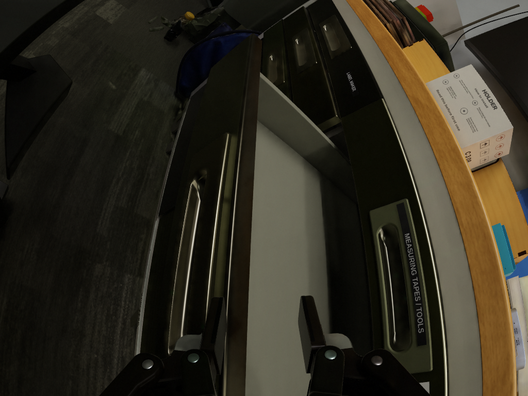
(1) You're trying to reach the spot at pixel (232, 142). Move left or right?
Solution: Left.
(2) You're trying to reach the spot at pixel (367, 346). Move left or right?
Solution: Right.
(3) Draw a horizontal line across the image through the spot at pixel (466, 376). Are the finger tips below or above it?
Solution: Above.
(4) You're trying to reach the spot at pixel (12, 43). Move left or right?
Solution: Left.
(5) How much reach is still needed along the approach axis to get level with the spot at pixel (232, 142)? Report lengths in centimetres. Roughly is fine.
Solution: Roughly 10 centimetres.
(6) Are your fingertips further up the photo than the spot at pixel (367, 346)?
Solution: Yes.
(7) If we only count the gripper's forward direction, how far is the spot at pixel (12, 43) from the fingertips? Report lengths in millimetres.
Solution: Roughly 26 millimetres.
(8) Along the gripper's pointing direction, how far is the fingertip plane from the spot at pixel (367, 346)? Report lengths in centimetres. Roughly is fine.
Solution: Roughly 20 centimetres.
